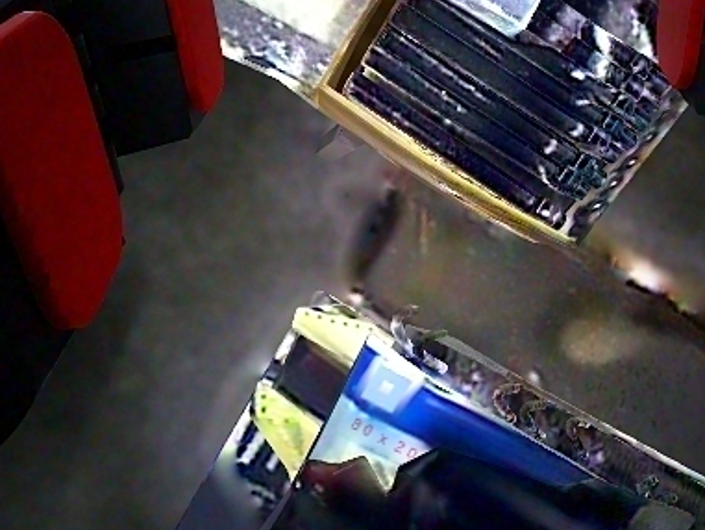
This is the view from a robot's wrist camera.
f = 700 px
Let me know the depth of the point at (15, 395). 76 millimetres
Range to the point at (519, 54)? 527 millimetres
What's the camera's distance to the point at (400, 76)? 507 millimetres
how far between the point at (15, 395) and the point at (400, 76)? 461 millimetres
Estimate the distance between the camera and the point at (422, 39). 512 millimetres
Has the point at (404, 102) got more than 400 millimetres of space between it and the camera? yes
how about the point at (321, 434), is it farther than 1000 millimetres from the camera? no
